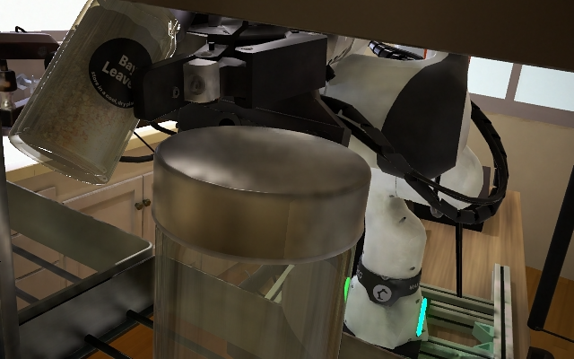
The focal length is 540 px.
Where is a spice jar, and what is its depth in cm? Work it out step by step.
Pixel: (74, 104)
Edge pixels: (52, 59), (133, 101)
Span in the image = √((133 - 52)² + (101 - 59)²) = 91 px
Physical span ≈ 3.6 cm
Depth = focal length × physical span / span in the image = 540 × 3.6 / 91 = 21.4 cm
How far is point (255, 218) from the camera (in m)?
0.093
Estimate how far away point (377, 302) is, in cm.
99.3
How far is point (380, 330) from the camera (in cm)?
100.6
